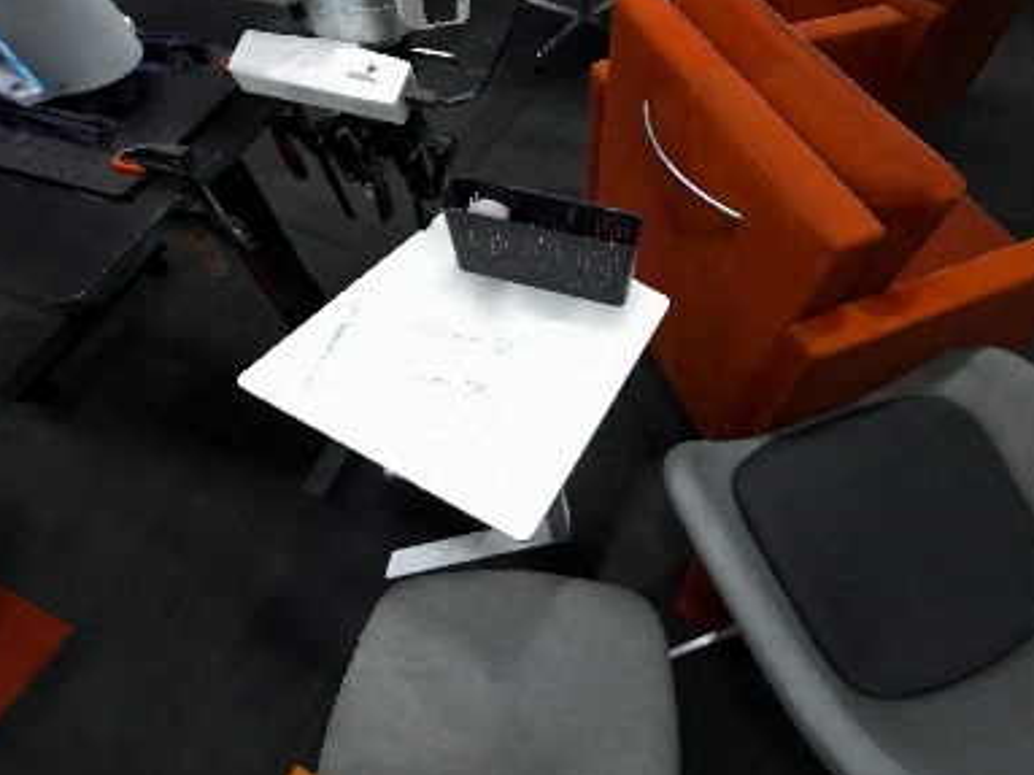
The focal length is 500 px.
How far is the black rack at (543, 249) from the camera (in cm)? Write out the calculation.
Real size ≈ 25.4 cm
Edge pixels: (442, 213), (636, 256)
Size in pixels = √((636 − 442)² + (256 − 213)²) = 199 px
Distance = focal length × real size ÷ size in pixels = 500 × 25.4 ÷ 199 = 63.8 cm
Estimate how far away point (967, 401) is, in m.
0.939
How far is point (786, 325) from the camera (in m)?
0.789
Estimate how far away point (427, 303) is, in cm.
70.5
